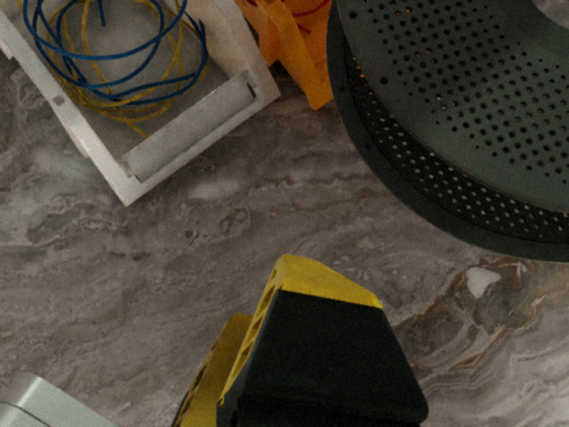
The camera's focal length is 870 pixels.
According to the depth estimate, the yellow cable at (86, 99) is 54.7 centimeters from the camera.
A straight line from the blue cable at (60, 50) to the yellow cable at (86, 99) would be 5.9 centimeters long.
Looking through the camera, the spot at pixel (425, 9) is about 32.7 centimeters away.
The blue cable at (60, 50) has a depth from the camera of 49.2 centimeters.
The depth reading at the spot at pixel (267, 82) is 54.3 centimeters.
